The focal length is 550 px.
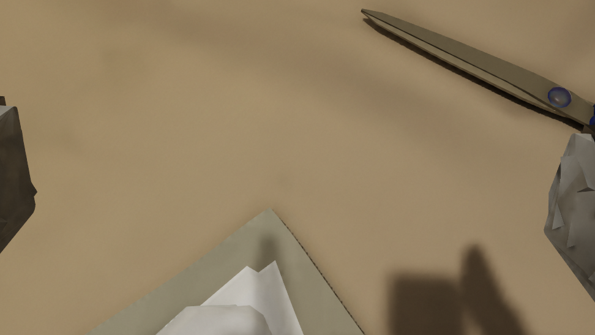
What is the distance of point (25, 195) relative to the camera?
7.0 cm

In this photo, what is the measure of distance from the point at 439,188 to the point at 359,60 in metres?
0.07

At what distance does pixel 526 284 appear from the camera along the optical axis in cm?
22.5

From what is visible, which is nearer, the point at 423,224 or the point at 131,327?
the point at 131,327

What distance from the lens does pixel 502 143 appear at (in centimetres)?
24.9

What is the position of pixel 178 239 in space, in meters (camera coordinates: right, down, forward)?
(-0.049, 0.030, 0.229)

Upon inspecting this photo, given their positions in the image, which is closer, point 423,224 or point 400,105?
point 423,224

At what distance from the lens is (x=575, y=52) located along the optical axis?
0.880 ft

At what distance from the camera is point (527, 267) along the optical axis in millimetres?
228

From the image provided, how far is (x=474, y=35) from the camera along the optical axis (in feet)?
0.89

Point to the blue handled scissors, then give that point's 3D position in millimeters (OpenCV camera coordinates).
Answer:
(532, 92), at (106, -34, 248)

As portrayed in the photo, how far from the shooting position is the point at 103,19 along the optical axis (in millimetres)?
269

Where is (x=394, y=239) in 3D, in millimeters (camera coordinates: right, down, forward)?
(41, 30, 231)

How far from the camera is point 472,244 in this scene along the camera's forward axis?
231 mm

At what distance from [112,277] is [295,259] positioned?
74 mm

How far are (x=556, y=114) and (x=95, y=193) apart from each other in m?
0.21

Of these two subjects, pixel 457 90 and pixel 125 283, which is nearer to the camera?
pixel 125 283

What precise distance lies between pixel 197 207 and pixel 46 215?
63 mm
